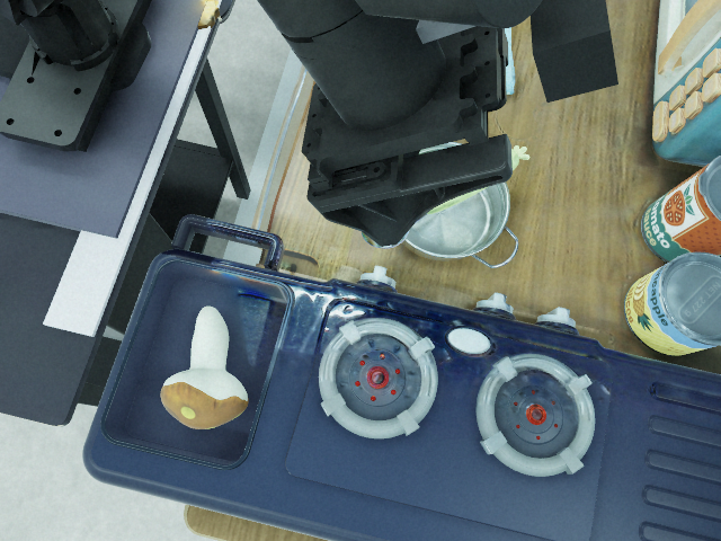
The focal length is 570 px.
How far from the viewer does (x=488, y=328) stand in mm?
408

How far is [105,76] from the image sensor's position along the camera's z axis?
1.550 feet

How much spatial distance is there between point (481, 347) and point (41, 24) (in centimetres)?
39.9

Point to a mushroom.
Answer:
(205, 408)

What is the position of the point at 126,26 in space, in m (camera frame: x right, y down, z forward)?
(-0.199, -0.208, 0.486)

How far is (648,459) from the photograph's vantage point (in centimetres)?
38.4

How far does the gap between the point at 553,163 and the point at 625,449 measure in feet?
0.795

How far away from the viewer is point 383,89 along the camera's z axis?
0.797ft

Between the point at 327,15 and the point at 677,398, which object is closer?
the point at 327,15

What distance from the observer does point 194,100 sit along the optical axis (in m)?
1.277

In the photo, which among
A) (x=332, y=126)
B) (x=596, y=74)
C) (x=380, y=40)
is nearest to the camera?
(x=596, y=74)

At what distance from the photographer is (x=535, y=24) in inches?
8.02

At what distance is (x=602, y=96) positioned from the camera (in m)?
0.522

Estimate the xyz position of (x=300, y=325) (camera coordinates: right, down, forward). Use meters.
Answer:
(-0.043, 0.039, 0.403)

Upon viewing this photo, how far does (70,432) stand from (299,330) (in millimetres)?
863

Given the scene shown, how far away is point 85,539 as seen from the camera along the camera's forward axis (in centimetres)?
100.8

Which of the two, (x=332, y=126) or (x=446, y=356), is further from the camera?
(x=446, y=356)

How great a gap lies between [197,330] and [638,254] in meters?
0.360
